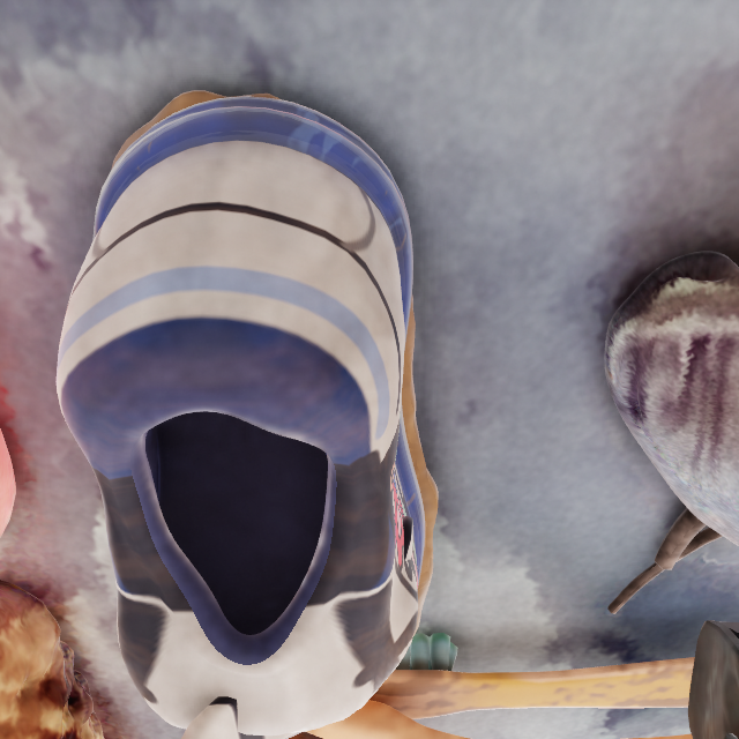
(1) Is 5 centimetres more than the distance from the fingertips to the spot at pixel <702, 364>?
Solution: No
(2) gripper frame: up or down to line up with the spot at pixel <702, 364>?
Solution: Up
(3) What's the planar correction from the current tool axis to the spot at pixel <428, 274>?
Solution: Right by 1.6 centimetres; up by 3.3 centimetres
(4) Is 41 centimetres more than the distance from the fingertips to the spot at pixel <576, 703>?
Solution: Yes
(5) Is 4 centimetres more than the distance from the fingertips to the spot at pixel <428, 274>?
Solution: No
